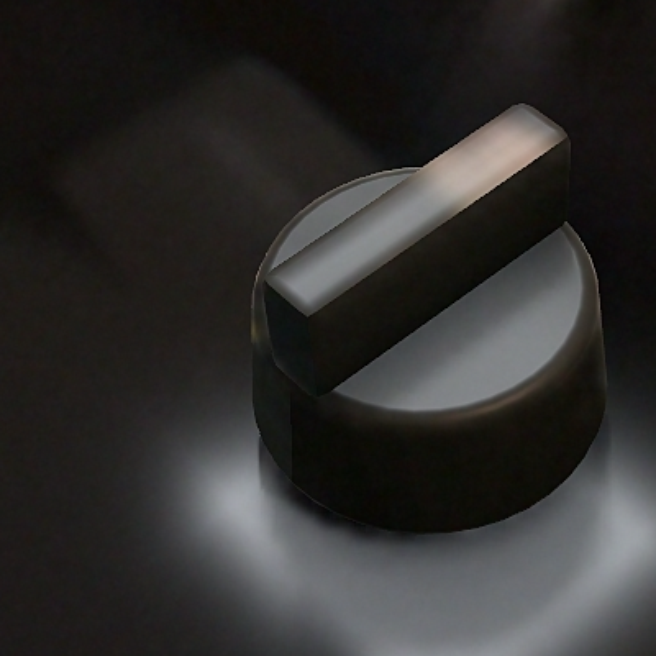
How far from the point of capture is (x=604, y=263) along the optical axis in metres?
0.25

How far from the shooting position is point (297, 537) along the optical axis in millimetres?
229

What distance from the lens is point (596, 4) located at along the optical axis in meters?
0.28

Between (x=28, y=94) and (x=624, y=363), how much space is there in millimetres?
99

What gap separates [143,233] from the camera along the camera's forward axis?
10.34 inches

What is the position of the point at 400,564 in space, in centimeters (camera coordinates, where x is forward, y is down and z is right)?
(22.5, 2.8, 0.9)

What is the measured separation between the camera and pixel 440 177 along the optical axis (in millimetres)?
212

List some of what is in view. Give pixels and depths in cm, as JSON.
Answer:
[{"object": "black stove knob", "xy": [482, 314], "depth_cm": 21.8}]

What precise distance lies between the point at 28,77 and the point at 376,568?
10.2 centimetres

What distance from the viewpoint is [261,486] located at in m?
0.23

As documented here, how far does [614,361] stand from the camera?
0.24 metres

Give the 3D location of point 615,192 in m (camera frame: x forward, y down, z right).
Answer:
(0.261, -0.018, 0.039)

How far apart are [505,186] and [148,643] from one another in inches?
2.62

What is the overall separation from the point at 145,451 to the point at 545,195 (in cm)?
6.0

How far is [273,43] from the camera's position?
285 millimetres
